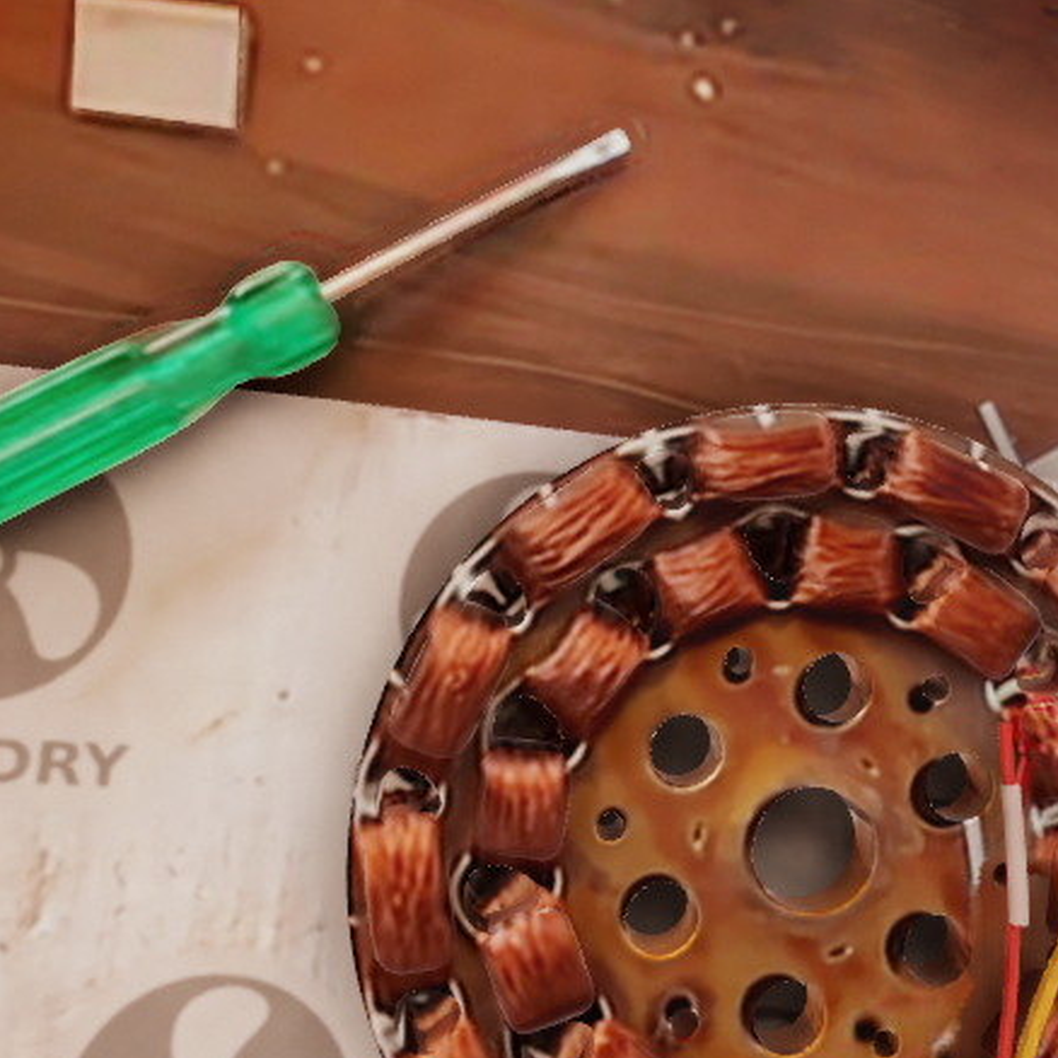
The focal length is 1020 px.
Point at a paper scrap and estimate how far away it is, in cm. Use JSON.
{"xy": [165, 71], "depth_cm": 16.4}
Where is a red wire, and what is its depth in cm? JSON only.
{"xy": [1018, 919], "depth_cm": 14.2}
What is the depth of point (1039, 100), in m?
0.183
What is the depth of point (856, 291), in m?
0.177
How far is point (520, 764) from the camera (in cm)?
14.5
